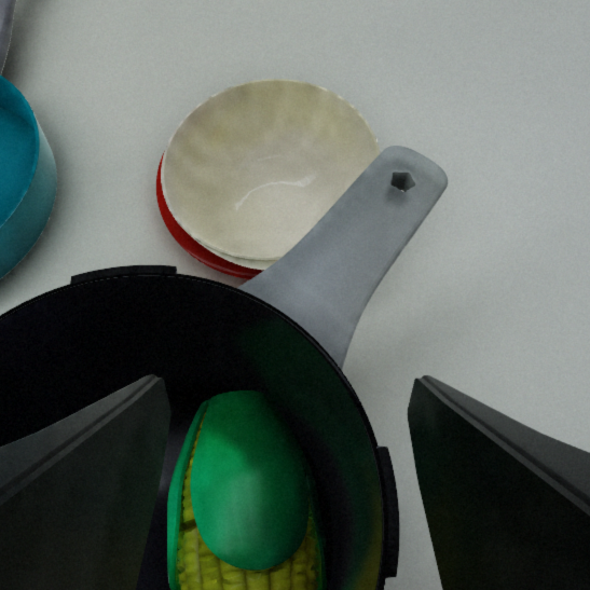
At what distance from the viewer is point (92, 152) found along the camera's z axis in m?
0.270

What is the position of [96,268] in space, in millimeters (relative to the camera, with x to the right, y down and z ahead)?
(-82, -11, 247)

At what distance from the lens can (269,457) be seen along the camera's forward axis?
0.173 metres

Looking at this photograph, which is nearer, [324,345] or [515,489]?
[515,489]

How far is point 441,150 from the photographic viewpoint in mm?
272

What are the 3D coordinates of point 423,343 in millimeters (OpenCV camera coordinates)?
(50, 19, 236)

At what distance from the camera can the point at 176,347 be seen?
0.632ft

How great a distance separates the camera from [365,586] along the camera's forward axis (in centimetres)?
13.6

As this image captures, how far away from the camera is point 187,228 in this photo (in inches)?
8.13

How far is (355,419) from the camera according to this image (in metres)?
0.145

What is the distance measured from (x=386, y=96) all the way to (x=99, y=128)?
13.5 cm

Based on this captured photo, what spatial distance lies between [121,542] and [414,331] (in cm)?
17.1

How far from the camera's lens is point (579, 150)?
10.75 inches

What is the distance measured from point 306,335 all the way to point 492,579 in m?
0.084

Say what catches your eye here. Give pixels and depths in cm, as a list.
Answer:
- toy corn (228, 484): 16.6 cm

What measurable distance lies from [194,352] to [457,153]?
0.155m

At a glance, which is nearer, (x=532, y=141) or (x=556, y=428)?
(x=556, y=428)

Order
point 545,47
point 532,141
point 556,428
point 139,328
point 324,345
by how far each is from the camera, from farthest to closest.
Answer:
point 545,47
point 532,141
point 556,428
point 139,328
point 324,345
